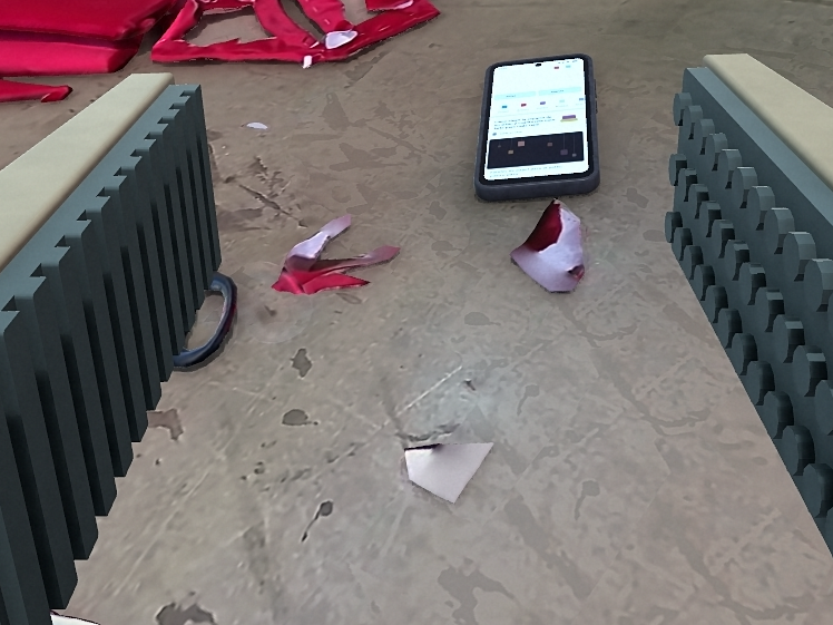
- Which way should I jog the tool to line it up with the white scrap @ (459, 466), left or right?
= right
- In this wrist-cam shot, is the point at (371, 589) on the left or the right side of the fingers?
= left
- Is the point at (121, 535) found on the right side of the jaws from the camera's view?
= No
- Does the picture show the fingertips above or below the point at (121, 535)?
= Above
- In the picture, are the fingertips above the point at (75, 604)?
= Yes
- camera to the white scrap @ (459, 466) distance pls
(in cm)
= 47.9
